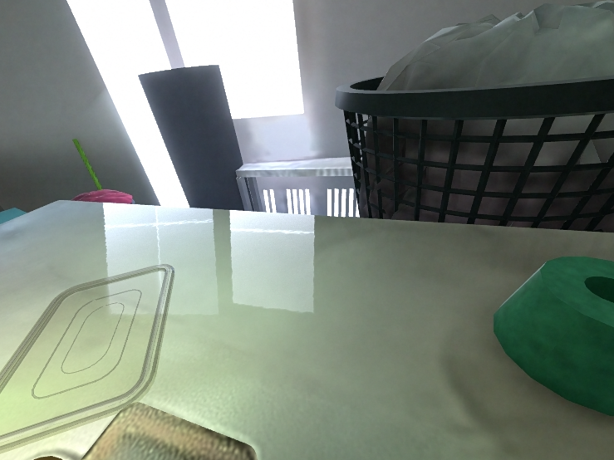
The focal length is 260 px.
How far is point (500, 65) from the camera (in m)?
0.260
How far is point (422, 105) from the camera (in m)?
0.238
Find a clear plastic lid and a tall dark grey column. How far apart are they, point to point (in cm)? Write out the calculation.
Clear plastic lid: at (77, 345), depth ≈ 16.9 cm
Tall dark grey column: at (210, 129), depth ≈ 98.8 cm
Offset across the image ≈ 52.8 cm
Depth offset = 98.8 - 16.9 = 81.9 cm
Total distance = √(offset across the image² + depth offset²) = √(52.8² + 81.9²) = 97.4 cm
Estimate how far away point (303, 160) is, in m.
1.130
